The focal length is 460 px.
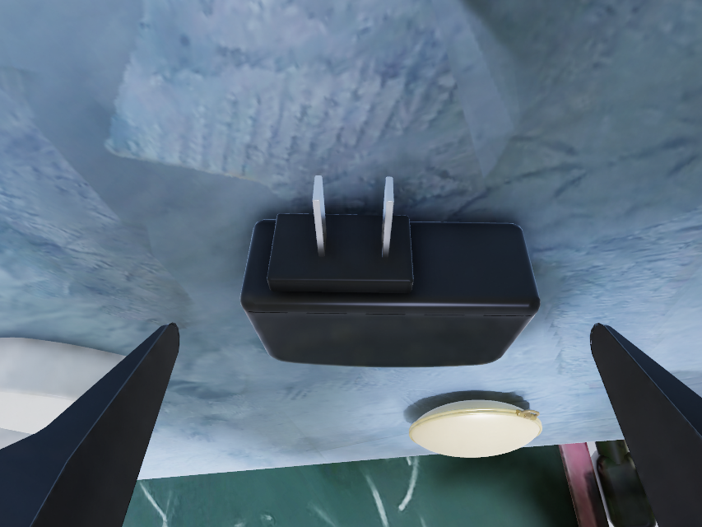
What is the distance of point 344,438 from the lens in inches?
9.82

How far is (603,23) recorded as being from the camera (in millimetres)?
67

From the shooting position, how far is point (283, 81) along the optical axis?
0.077 m

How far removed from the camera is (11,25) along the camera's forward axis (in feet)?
0.233

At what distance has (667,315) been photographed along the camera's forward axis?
136mm

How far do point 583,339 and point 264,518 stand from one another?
1.402 ft

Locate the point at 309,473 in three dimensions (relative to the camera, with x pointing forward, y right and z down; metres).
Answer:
(0.465, -0.041, 0.212)

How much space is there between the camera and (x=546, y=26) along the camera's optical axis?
0.223 feet

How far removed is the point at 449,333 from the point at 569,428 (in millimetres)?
173

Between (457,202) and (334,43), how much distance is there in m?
0.043

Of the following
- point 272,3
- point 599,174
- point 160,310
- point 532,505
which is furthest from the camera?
point 532,505

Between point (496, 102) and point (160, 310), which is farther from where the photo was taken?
point (160, 310)

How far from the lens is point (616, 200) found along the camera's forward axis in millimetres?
97

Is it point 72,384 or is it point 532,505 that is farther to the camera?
point 532,505

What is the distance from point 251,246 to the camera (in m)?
0.099

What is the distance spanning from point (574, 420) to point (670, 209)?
15.3cm

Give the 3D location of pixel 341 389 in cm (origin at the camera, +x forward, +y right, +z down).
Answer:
(19.1, -0.4, 5.2)
